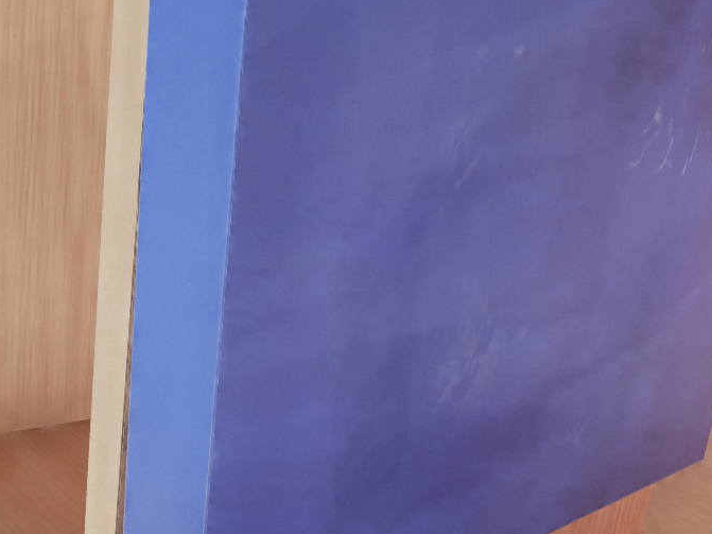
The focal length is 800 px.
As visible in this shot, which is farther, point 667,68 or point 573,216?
point 667,68

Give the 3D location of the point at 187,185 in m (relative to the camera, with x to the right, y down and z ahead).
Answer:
(-0.039, -0.019, 0.183)

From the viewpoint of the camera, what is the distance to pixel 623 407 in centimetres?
33.7

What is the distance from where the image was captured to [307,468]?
0.208 metres

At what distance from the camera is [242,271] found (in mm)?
179

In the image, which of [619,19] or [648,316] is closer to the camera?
[619,19]

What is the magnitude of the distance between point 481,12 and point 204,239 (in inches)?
3.84

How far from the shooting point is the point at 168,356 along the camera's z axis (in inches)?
7.56

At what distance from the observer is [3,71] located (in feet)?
1.836

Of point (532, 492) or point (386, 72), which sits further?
point (532, 492)

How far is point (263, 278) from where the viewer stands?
18.4cm

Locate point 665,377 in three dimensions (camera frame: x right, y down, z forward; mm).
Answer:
(136, 49, 360)

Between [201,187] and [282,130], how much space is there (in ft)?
0.073

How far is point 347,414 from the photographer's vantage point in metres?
0.215

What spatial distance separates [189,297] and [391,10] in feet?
0.271

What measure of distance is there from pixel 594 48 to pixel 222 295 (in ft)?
0.497

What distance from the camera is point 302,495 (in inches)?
8.22
